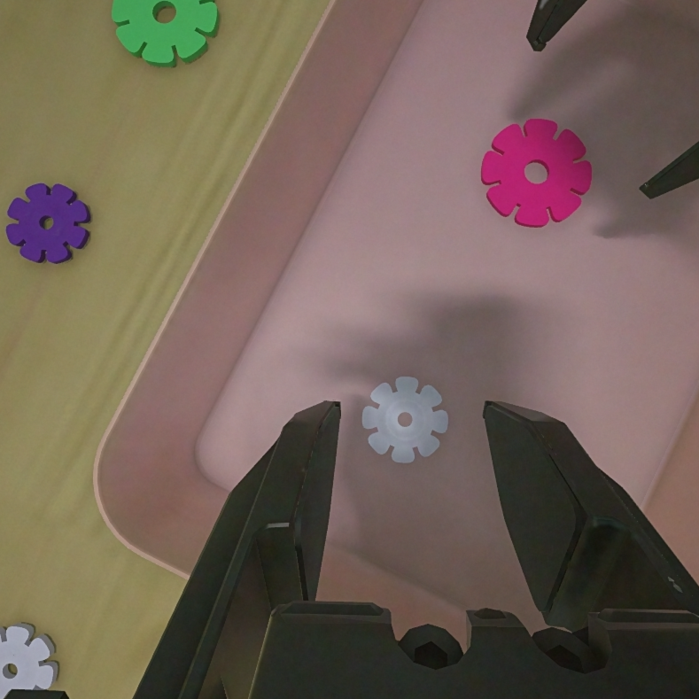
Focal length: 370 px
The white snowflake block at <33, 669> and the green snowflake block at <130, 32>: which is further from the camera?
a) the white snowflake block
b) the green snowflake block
b)
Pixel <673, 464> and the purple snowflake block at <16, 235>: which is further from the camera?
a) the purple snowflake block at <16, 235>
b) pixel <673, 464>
a)
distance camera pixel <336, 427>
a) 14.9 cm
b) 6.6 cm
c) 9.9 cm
c)
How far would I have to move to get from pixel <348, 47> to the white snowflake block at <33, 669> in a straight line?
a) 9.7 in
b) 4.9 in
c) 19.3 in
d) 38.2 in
a)
